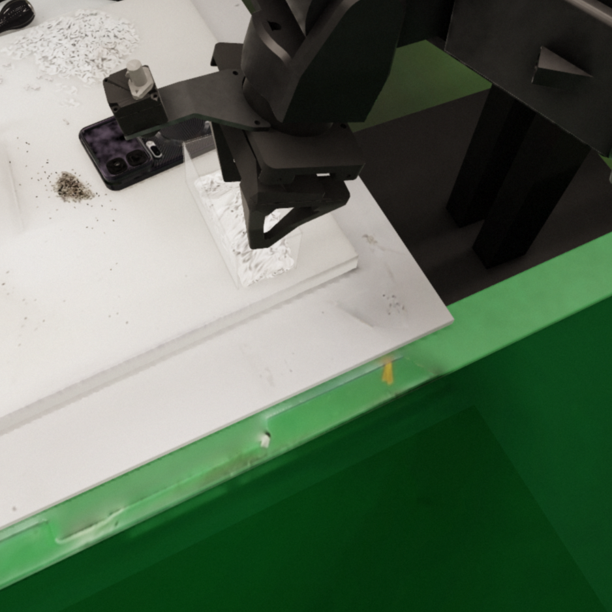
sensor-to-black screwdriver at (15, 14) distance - 27.1 inches
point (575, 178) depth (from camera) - 48.6 inches
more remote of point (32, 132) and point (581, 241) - point (581, 241)
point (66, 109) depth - 24.8 inches
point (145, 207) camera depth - 22.8 inches
